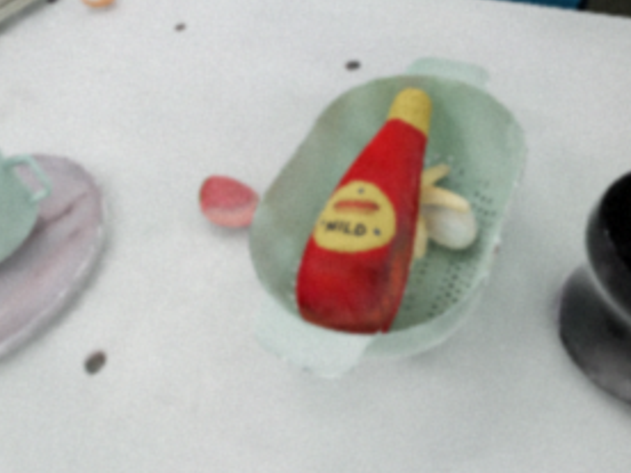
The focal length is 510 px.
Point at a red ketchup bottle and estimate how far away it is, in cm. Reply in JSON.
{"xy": [364, 282], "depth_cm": 34.1}
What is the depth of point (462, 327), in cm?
41.3
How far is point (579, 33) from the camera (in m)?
0.650
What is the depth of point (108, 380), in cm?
42.2
